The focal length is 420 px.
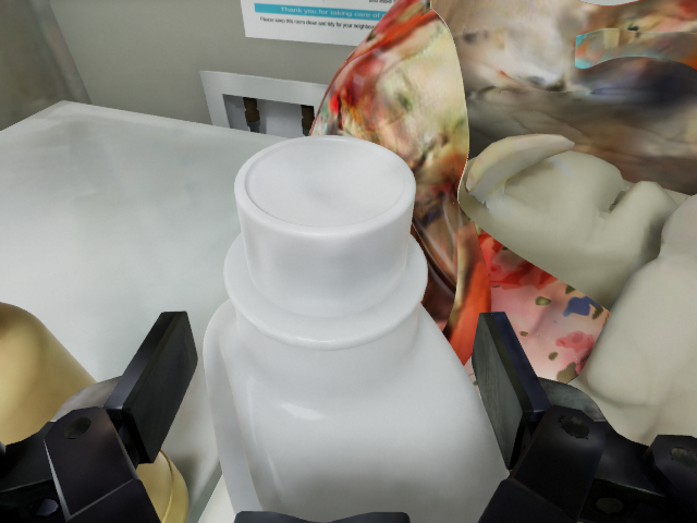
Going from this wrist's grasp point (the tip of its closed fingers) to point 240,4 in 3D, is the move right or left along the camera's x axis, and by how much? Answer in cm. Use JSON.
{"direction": "left", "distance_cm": 18.1}

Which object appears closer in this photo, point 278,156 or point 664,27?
point 278,156

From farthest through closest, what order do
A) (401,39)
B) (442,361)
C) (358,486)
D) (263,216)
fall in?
(401,39), (442,361), (358,486), (263,216)

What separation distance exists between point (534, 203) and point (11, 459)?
36.3 centimetres

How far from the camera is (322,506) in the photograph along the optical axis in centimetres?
11.2

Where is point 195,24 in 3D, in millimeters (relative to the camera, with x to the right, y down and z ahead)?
(-279, -432, 774)

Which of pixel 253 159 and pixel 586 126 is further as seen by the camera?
pixel 586 126

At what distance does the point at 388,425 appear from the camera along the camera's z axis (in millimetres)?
123

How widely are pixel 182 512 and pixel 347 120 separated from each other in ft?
0.98

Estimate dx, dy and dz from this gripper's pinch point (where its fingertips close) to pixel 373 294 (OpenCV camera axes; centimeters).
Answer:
(1.1, -0.7, -3.3)

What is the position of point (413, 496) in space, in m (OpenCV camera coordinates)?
(0.018, 0.065, 0.117)

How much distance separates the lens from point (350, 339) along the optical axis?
10.5cm

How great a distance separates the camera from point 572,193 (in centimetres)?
33.6

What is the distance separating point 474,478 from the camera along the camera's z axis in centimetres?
12.2

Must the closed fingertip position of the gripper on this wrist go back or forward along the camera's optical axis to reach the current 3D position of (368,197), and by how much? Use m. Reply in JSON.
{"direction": "back", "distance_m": 0.037}

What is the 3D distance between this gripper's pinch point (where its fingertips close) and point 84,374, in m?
0.16

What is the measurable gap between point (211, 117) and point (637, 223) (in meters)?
0.81

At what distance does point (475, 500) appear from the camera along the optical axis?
0.395 ft

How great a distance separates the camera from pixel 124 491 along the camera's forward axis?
7.0cm

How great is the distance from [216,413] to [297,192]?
0.310 ft

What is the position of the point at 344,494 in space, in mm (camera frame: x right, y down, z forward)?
(-1, 62, 114)

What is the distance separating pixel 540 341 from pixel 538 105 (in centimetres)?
28.8

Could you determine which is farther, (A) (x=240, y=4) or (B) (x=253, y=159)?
(A) (x=240, y=4)

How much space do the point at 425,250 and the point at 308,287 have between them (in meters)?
0.25

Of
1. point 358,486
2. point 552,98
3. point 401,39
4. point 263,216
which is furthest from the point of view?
point 552,98

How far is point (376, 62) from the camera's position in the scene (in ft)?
0.94

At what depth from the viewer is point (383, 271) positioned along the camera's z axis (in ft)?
0.35
